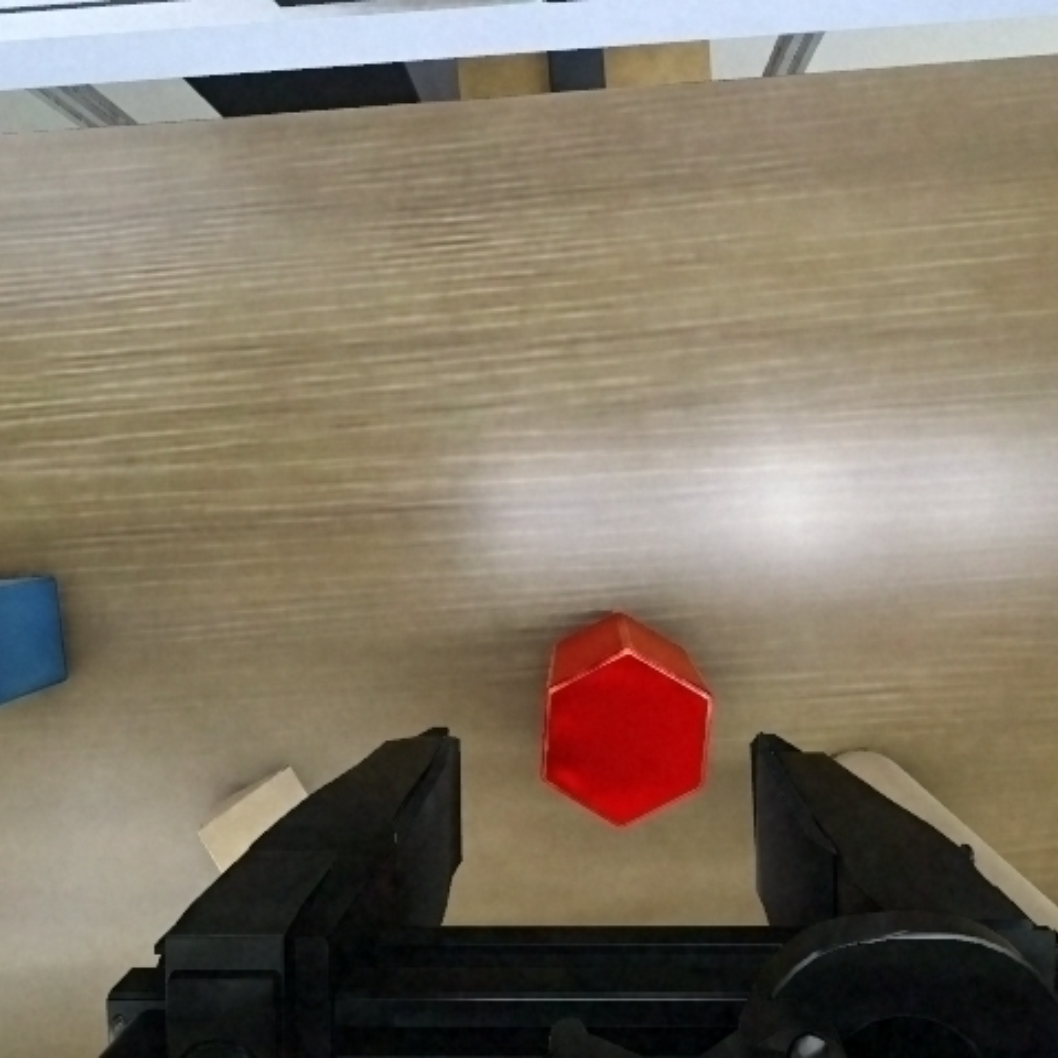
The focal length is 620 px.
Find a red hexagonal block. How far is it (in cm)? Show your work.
Position in the image: (640, 746)
Endpoints: (615, 826), (637, 621)
Apparent span = √((637 - 615)² + (826 - 621)²) = 206 px
Real span ≈ 5.0 cm
Distance from the camera = focal length · real span / apparent span = 620 · 5.0 / 206 = 15.0 cm
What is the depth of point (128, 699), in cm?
17.9
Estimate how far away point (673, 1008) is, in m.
0.062
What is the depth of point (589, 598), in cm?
17.7
